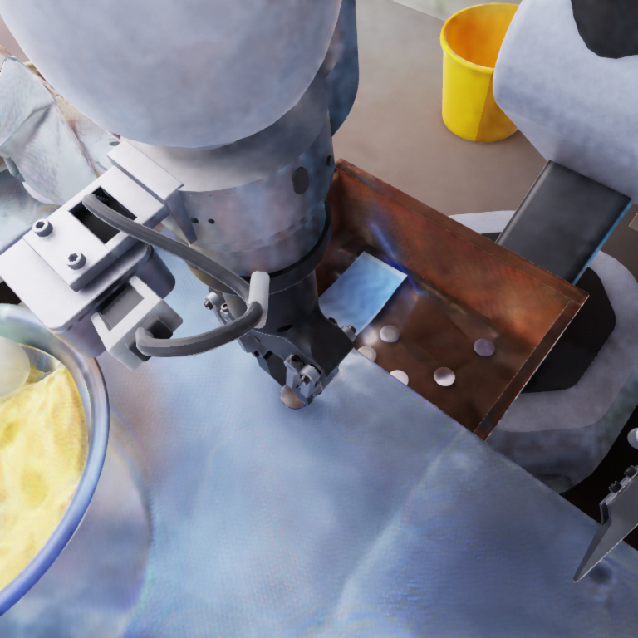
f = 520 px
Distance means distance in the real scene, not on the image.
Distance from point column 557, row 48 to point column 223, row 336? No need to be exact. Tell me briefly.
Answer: Approximately 44 cm.
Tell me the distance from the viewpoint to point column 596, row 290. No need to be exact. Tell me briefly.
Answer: Roughly 93 cm from the viewpoint.
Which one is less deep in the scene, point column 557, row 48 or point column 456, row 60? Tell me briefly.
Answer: Point column 557, row 48 is closest.
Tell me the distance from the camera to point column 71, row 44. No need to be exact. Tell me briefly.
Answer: The depth is 12 cm.
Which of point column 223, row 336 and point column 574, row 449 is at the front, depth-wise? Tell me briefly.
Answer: It's point column 223, row 336.
